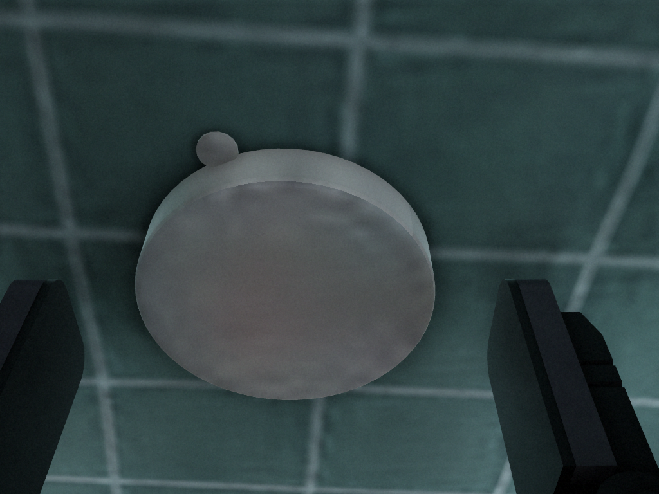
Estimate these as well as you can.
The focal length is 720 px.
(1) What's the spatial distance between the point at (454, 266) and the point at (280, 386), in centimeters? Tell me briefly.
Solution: approx 4.1 centimetres
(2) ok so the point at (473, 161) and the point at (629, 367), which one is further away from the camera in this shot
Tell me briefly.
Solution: The point at (629, 367) is deeper.
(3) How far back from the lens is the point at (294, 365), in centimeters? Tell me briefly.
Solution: Depth: 13.5 centimetres.
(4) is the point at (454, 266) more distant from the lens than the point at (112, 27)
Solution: Yes
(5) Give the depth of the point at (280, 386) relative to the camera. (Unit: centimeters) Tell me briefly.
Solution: I'd say 13.9 centimetres.
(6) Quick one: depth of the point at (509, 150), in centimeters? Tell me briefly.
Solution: 11.7 centimetres or so.
